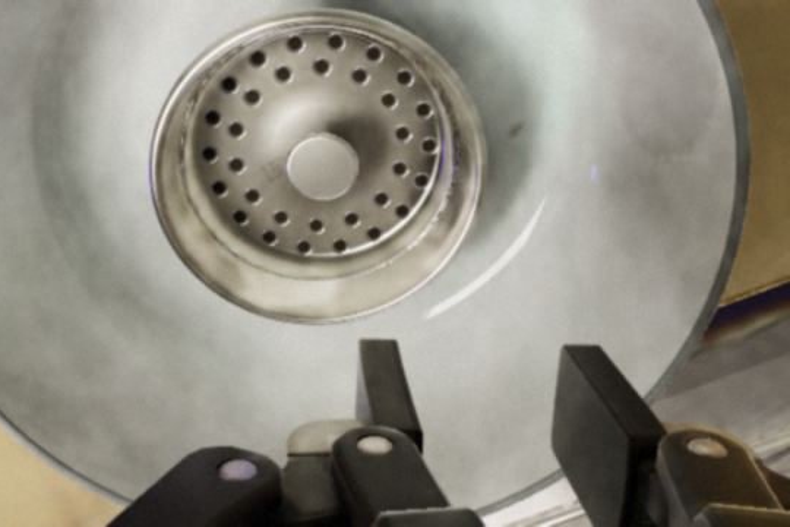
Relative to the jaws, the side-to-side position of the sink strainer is 0.02 m left.
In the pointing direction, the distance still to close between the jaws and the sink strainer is 0.07 m.
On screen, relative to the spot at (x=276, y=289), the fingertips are lower.
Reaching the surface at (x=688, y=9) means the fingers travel 0.04 m right, 0.07 m up and 0.03 m forward.
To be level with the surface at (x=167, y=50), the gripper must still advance 0.09 m.
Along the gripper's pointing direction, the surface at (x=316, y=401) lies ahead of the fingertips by 0.09 m.
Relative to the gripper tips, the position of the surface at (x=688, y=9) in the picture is higher.
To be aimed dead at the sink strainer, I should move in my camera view up.
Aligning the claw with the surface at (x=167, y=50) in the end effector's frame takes 0.06 m left and 0.06 m up.
